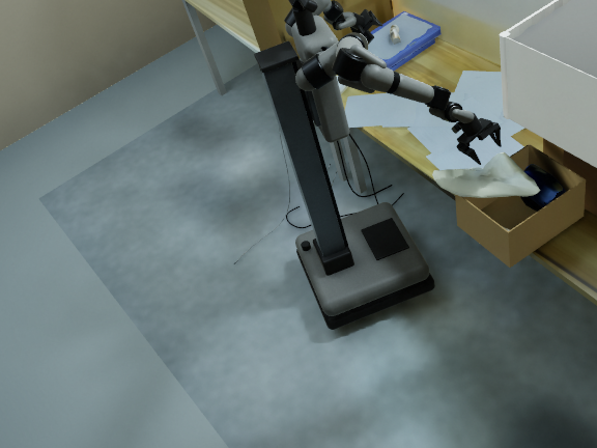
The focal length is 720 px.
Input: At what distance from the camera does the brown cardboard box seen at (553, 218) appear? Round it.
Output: 2.2 m
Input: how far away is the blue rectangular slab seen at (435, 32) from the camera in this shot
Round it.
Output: 3.1 m
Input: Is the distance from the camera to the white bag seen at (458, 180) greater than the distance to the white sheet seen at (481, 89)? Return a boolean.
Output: False
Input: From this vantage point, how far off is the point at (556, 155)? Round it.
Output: 2.3 m
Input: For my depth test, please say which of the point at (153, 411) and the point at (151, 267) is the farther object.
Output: The point at (151, 267)
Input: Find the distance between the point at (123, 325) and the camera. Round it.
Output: 3.4 m
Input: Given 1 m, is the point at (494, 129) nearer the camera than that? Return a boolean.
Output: False
